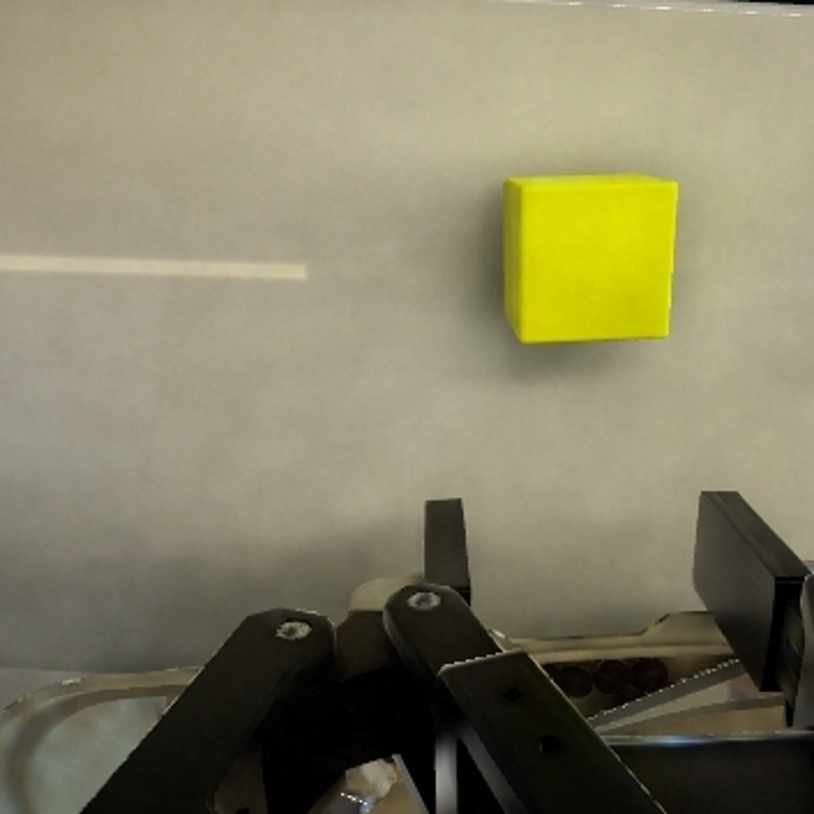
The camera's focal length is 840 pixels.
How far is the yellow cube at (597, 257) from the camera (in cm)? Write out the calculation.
Actual span ≈ 3.2 cm
Edge pixels: (505, 260), (672, 256)
Span in the image = √((672 − 505)² + (260 − 256)²) = 167 px
Distance = focal length × actual span ÷ span in the image = 840 × 3.2 ÷ 167 = 16.1 cm
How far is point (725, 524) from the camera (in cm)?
15.2
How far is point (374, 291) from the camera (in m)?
0.178
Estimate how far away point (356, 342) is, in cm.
18.1
